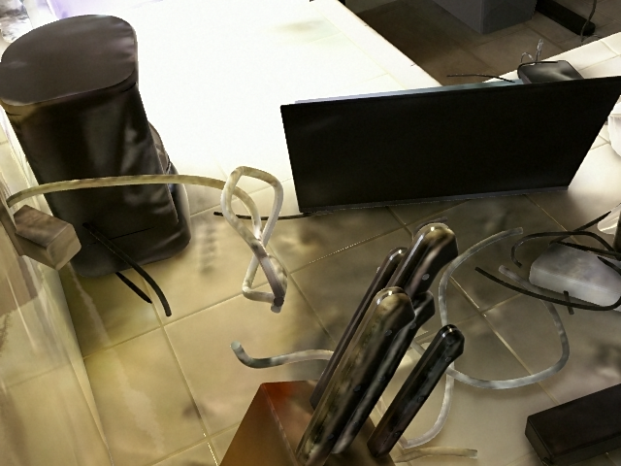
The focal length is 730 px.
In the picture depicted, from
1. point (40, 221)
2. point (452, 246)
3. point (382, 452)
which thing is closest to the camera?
point (452, 246)

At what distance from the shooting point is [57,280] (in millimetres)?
832

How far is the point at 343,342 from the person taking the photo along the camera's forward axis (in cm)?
47.2

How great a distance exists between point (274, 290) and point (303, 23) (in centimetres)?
86.6

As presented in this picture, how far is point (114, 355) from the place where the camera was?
773 mm

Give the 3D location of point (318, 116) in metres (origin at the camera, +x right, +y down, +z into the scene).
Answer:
(0.008, -0.112, 0.705)

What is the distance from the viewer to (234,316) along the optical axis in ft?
2.61

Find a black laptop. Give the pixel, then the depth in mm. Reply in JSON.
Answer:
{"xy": [555, 116], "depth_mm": 731}

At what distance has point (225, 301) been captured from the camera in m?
0.81

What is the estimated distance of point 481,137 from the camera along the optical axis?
29.90 inches

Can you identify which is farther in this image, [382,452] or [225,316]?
[225,316]

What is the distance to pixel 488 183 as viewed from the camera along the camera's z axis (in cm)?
86.1

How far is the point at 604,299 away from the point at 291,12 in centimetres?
78.4

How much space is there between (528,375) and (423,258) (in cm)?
36.0

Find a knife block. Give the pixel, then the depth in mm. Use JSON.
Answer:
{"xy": [327, 424], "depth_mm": 431}

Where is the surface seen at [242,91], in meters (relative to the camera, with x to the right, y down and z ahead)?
(-0.105, -0.216, 1.119)

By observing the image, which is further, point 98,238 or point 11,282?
point 98,238

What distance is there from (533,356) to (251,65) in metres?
0.67

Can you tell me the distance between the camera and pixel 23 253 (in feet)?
1.97
